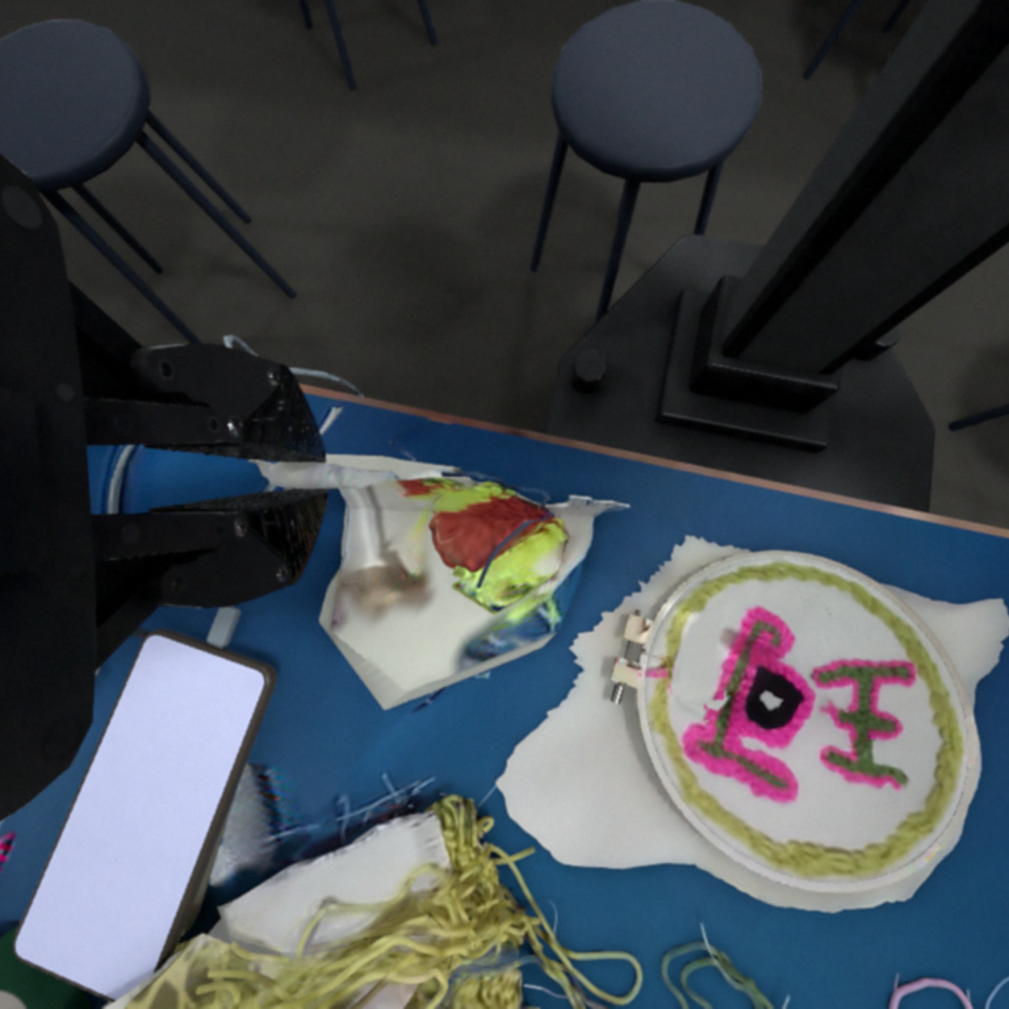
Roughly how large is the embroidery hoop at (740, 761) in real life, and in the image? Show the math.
Physical size ≈ 16.4 cm
Opposite edges: (717, 877), (784, 551)
Size in the image = √((784 − 717)² + (877 − 551)²) = 333 px
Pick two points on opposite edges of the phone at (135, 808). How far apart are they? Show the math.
Physical size ≈ 7.4 cm
Opposite edges: (80, 785), (215, 843)
Size in the image = √((215 − 80)² + (843 − 785)²) = 147 px
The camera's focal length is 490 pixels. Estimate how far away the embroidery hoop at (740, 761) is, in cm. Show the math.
Depth = focal length × physical size ÷ size in the image = 490 × 16.4 ÷ 333 = 24.1 cm
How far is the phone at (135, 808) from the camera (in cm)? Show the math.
Depth = focal length × physical size ÷ size in the image = 490 × 7.4 ÷ 147 = 24.7 cm
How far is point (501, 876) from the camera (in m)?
0.255
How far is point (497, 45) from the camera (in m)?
1.275
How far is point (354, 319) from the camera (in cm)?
114.5
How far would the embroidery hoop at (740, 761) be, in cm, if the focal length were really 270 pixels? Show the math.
Depth = focal length × physical size ÷ size in the image = 270 × 16.4 ÷ 333 = 13.3 cm
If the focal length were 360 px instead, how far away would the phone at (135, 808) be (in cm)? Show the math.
Depth = focal length × physical size ÷ size in the image = 360 × 7.4 ÷ 147 = 18.1 cm
